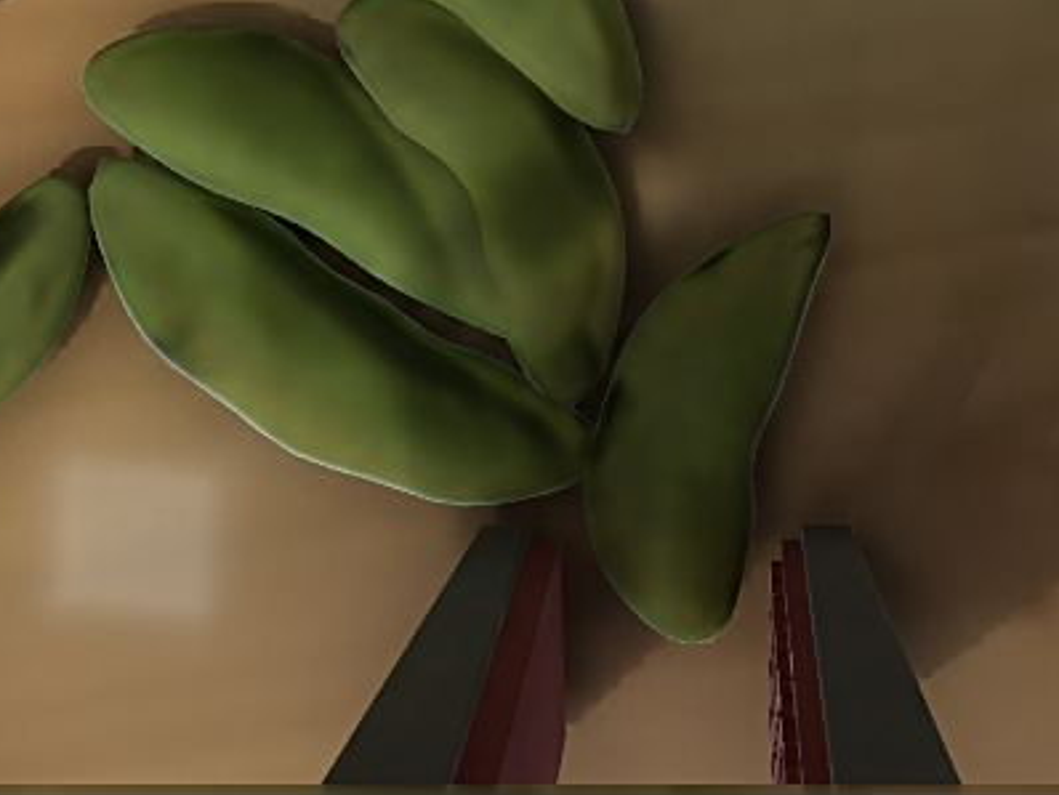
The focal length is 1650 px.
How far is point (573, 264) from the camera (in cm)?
14.5
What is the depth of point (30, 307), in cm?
14.5
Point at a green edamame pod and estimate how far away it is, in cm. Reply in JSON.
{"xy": [653, 538], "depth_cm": 15.0}
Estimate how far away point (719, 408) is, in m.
0.148
